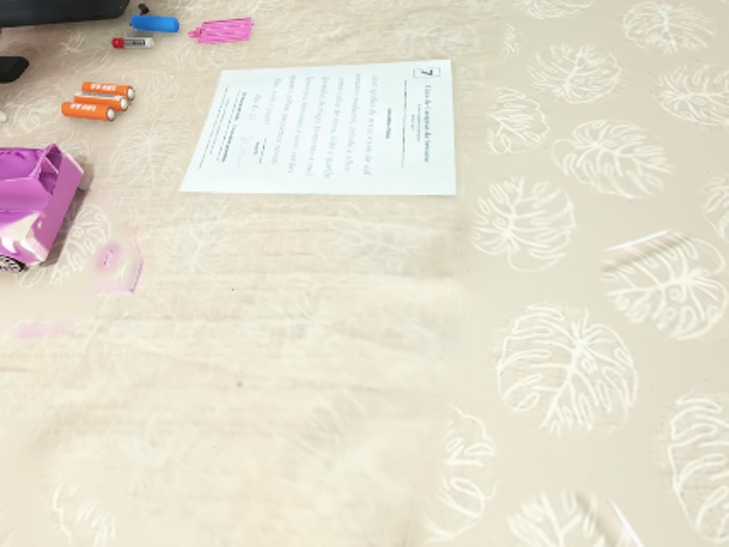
What's the distance to the white paper sheet at 378,139 from the camera position in cm? A rough figure will do.
Answer:
Looking through the camera, the white paper sheet at 378,139 is about 40 cm away.
Is the dark grey remote at 21,12 or the orange battery at 120,105 the nearer one?
Answer:
Between the dark grey remote at 21,12 and the orange battery at 120,105, the one that comes first in depth is the orange battery.
camera to the surface at 28,161 longer than camera to the surface at 374,81? (Y/N)
Answer:
N
Find the depth of the surface at 96,94. (Unit: cm) A rough figure will do.
Answer:
The surface at 96,94 lies at roughly 44 cm from the camera.
The orange battery at 120,105 to the white paper sheet at 378,139, how far in cm? A rough figure will do.
Answer:
The Euclidean distance from the orange battery at 120,105 to the white paper sheet at 378,139 measures 24 cm.
Are the camera and the surface at 381,175 more than 90 cm apart? (Y/N)
Answer:
N
How far is the surface at 221,110 from me, looking through this camera in cm? A rough figure will do.
Answer:
From the viewpoint of this photo, the surface at 221,110 is 44 cm away.
what is distance of the surface at 202,134 to the camera
(Unit: cm) A rough figure will do.
Answer:
The distance from the camera to the surface at 202,134 comes out to 42 cm.
